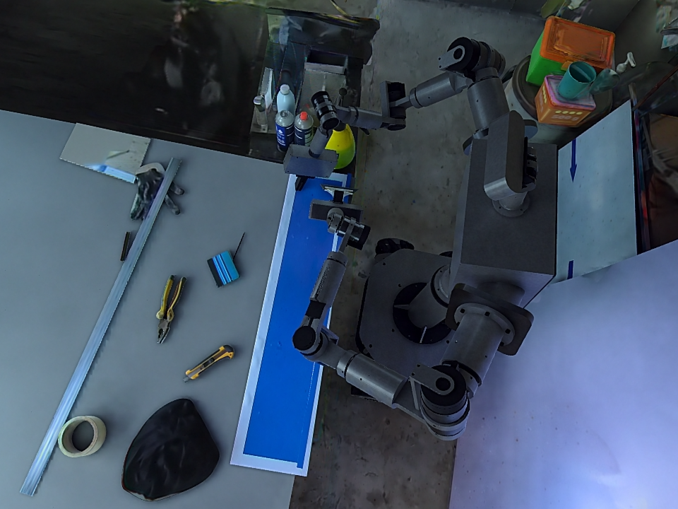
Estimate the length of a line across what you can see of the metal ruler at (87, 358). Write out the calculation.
Real span ~ 99.4 cm
Edges: (26, 494), (178, 159)
Span in the image = sqrt((178 - 26)**2 + (494 - 159)**2) = 368 px
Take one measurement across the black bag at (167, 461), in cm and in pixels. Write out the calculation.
Real span ~ 19.8 cm
Edges: (146, 422), (183, 491)
Span in the image = sqrt((183 - 146)**2 + (491 - 422)**2) = 78 px
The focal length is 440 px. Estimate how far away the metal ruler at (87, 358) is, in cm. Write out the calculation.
Depth = focal length * real span / span in the image = 440 * 99.4 / 368 = 118.8 cm
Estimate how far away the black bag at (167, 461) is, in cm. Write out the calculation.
Depth = focal length * real span / span in the image = 440 * 19.8 / 78 = 111.7 cm
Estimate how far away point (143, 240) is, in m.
1.31
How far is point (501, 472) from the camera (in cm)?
160.8
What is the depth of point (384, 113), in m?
1.31
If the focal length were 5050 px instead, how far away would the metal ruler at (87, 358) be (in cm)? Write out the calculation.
Depth = focal length * real span / span in the image = 5050 * 99.4 / 368 = 1364.0 cm
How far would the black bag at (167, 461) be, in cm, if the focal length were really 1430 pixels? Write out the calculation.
Depth = focal length * real span / span in the image = 1430 * 19.8 / 78 = 363.0 cm
